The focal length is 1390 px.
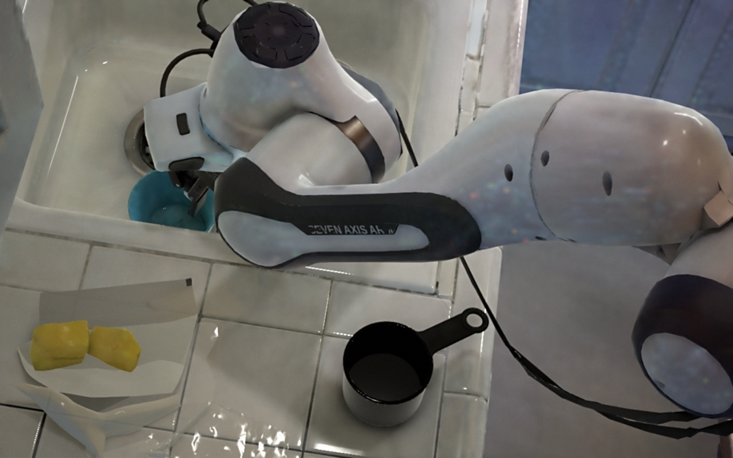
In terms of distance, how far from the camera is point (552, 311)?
2.314 m

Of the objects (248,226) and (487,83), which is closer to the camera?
(248,226)

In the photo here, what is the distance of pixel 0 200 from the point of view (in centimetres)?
71.0

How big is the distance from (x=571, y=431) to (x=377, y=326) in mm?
1088

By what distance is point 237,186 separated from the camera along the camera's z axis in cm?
110.4

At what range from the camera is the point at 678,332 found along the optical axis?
0.875 metres

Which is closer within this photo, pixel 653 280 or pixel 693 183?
pixel 693 183

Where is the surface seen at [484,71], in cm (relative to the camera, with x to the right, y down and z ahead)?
(11.9, -15.9, 141.1)

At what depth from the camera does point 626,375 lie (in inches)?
89.17

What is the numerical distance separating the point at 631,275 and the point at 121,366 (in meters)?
1.329

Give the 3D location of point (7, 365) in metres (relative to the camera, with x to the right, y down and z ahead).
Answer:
(-0.313, 0.119, 1.216)

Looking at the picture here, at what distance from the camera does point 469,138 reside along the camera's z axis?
1.004 metres

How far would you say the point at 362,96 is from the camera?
1.153 meters

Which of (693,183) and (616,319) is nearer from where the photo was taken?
(693,183)

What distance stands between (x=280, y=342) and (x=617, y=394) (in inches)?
44.22

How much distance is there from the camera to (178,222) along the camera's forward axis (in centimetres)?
151.8

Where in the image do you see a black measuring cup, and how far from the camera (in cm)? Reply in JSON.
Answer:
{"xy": [403, 373], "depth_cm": 123.2}

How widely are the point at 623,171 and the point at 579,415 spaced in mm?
1363
